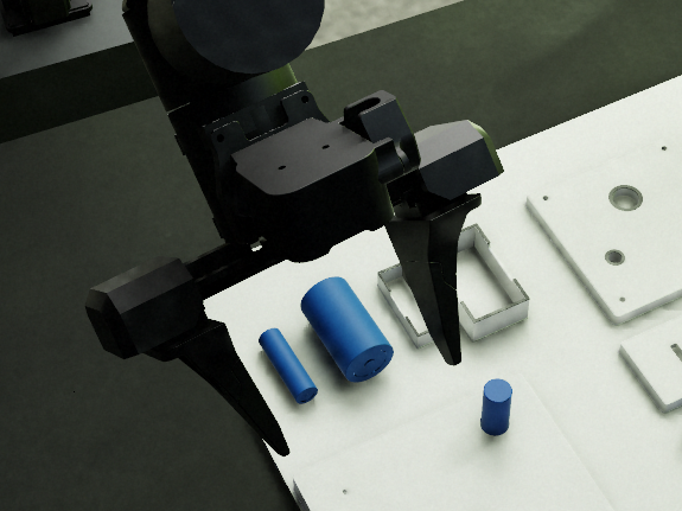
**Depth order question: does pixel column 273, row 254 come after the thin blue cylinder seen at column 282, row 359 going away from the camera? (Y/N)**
N.

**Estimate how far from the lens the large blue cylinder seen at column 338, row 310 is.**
880 mm, roughly.

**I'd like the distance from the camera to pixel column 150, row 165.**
About 1006 mm.

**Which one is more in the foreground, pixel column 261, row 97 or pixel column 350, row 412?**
Closer: pixel column 261, row 97

